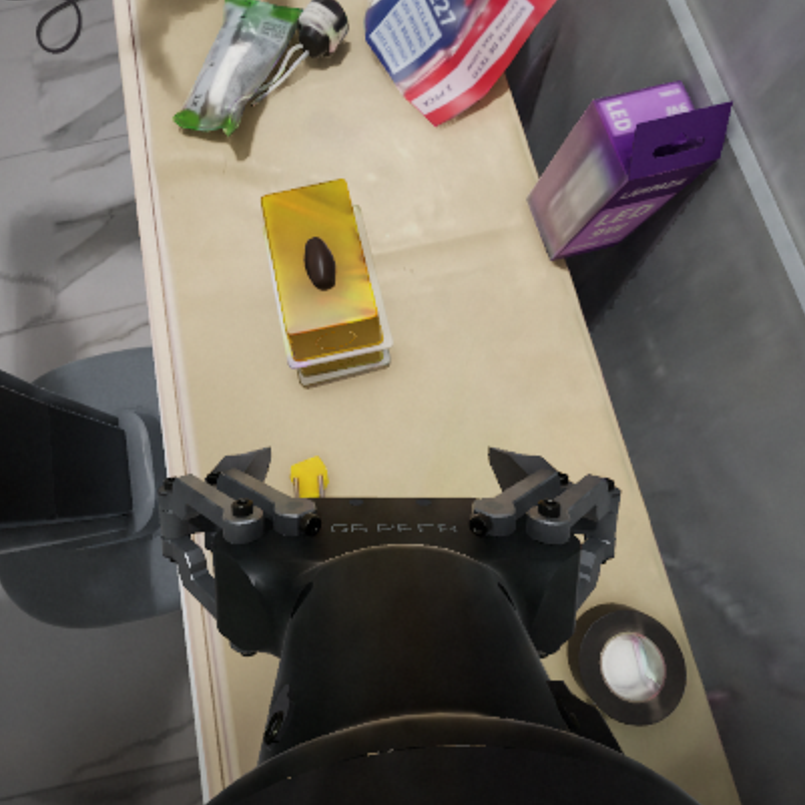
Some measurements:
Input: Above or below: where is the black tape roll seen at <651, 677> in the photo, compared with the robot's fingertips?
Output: below
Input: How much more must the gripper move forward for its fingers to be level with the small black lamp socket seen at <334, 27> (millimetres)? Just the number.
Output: 221
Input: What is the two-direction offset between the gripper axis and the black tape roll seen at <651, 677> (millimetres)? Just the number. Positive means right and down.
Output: 180, 171
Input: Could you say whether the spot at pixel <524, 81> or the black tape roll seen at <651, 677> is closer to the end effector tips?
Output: black tape roll seen at <651, 677>
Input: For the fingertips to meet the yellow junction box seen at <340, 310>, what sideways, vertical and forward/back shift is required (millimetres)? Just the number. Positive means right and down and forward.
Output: -20, -64, 48
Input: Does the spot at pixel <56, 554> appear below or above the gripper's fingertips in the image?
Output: below
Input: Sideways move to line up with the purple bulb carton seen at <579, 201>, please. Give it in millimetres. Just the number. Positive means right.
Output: 141
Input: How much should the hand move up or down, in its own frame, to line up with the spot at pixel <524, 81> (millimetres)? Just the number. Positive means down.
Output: -280
